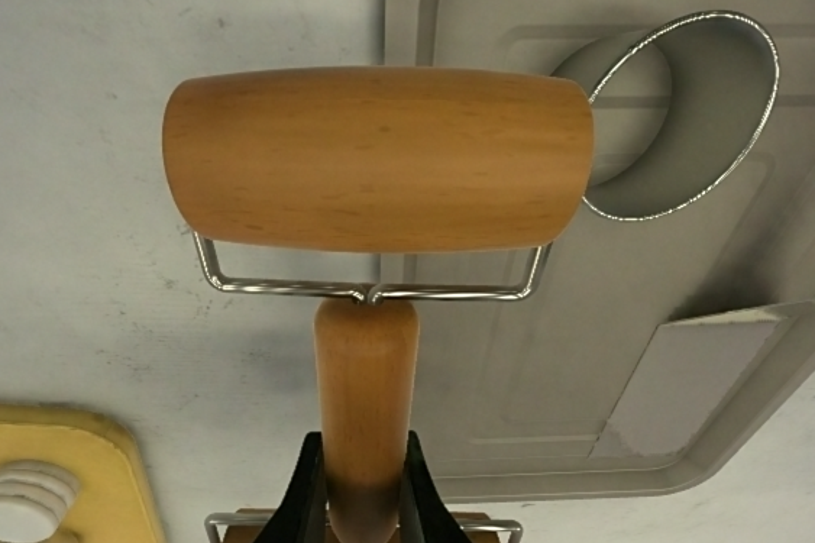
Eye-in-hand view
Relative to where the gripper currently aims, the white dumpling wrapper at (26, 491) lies 220 millimeters to the left and 100 millimeters down.
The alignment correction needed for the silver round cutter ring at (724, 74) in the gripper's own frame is 117 millimeters to the right and 127 millimeters up.
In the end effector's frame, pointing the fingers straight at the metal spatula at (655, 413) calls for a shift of 200 millimeters to the right and 57 millimeters down.
